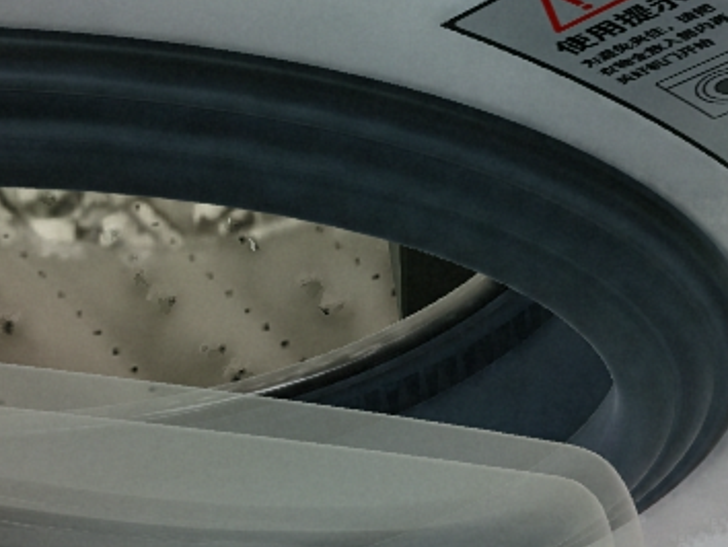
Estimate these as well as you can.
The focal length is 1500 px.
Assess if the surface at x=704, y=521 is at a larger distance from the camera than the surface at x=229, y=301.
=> no
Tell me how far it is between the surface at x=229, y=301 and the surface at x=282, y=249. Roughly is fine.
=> They're about 3 centimetres apart.
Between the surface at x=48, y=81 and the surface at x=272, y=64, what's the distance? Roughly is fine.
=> Somewhere around 3 centimetres.
